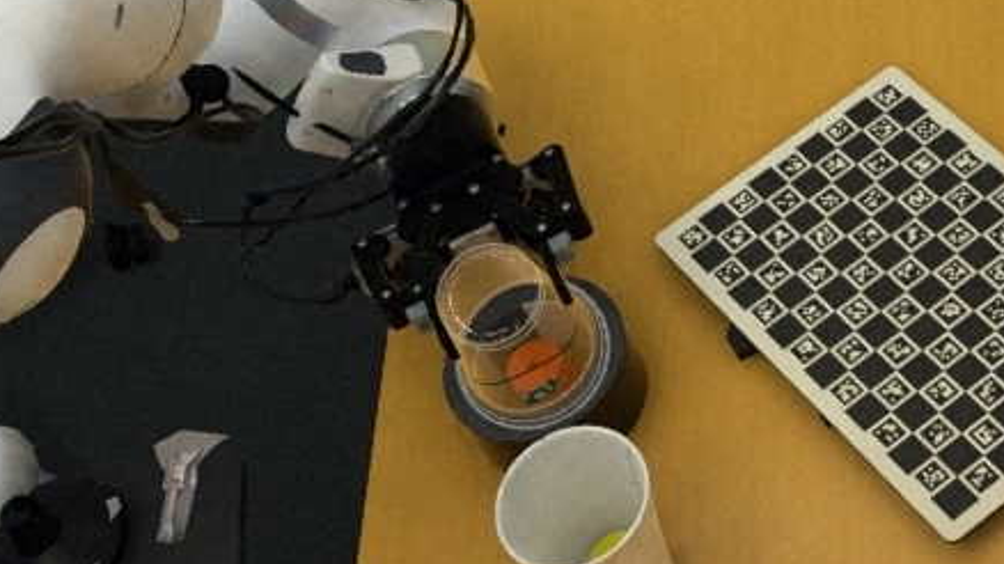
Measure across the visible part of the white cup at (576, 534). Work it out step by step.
Actual size ≈ 8.2 cm
Endpoints: (508, 552), (655, 514)
Apparent size = √((655 - 508)² + (552 - 514)²) = 152 px
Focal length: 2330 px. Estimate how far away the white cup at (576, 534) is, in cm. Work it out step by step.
Depth = focal length · actual size / apparent size = 2330 · 8.2 / 152 = 125.7 cm
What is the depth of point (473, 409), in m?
1.404
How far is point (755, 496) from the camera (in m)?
1.366
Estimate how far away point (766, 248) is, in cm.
146.1
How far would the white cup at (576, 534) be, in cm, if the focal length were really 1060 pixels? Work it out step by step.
Depth = focal length · actual size / apparent size = 1060 · 8.2 / 152 = 57.2 cm
